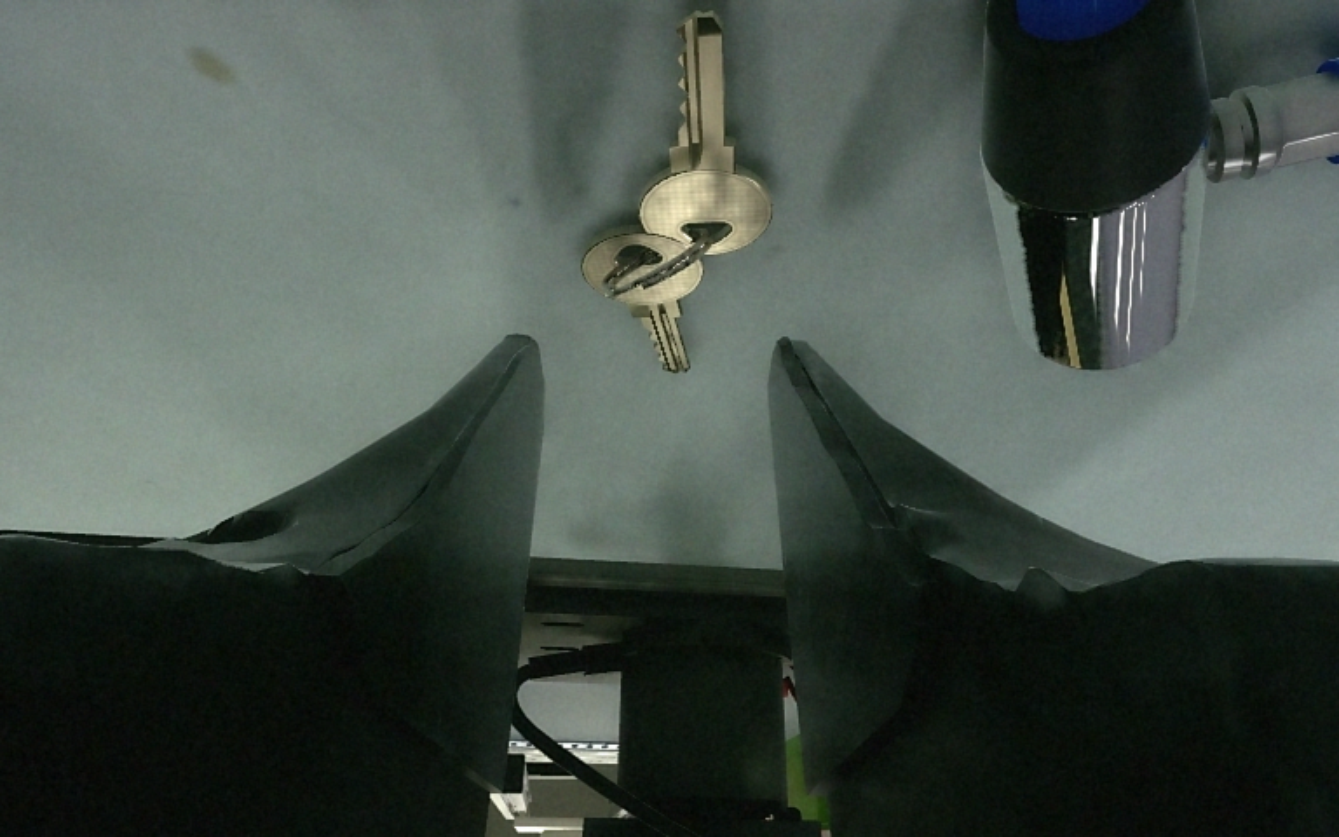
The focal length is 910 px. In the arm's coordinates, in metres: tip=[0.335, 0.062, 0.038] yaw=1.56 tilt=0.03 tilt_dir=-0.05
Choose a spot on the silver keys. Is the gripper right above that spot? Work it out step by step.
Silver keys: at (703, 163)
Where the gripper would land: (658, 255)
Error right in the image ≈ 0.007 m
Error up in the image ≈ 0.022 m
Image right, in the arm's axes = (cos(yaw), sin(yaw)) = (cos(1.56), sin(1.56)) = (0.011, 1.000)
Image up, in the arm's axes = (-sin(yaw), cos(yaw)) = (-1.000, 0.011)
Move = error right * image right + error up * image up = 0.007 * (0.011, 1.000) + 0.022 * (-1.000, 0.011) = (-0.022, 0.007) m
Goal = tip + move = (0.335, 0.062) + (-0.022, 0.007) = (0.313, 0.069) m
Length of the move = sqrt((-0.022)^2 + 0.007^2) = 0.023 m
Lined up (within 0.02 m)? 0.023 >= 0.02, so no
